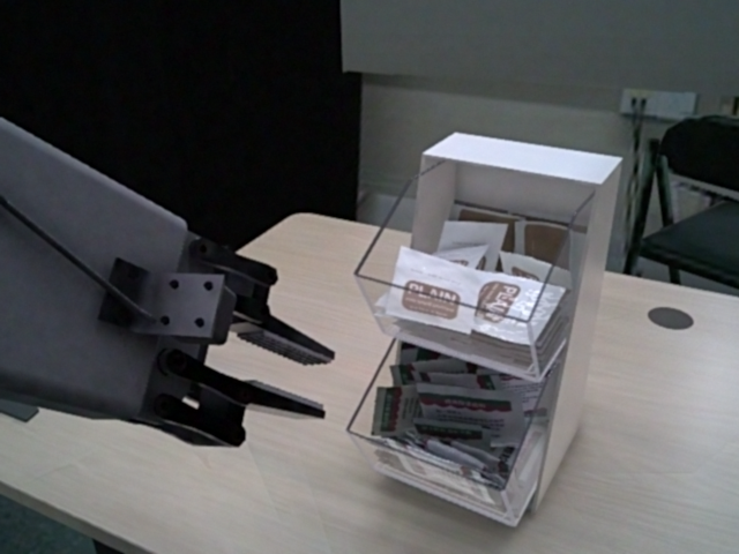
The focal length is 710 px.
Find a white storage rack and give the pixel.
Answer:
[560,438]

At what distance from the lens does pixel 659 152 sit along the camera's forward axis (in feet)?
5.833

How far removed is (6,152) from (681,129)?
68.33 inches

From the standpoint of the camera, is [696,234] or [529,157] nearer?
[529,157]

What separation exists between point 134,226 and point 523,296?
277mm

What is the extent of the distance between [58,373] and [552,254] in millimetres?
385

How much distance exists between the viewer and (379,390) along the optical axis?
1.723ft

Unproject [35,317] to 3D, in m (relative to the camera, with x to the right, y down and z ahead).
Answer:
(-0.125, 0.015, 0.265)

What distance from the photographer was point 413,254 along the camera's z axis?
0.517 m

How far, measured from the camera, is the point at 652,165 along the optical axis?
58.63 inches

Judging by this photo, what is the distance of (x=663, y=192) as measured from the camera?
161.0 centimetres

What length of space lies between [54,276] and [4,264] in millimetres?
19

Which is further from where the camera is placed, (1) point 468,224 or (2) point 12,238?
(1) point 468,224

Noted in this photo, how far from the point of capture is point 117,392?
28.8cm

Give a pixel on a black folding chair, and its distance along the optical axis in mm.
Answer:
[710,254], 1527 mm

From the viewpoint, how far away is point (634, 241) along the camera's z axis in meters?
1.578

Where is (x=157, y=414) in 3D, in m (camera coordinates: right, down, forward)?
(-0.091, 0.059, 0.306)

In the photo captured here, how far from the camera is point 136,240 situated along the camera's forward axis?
0.997 feet
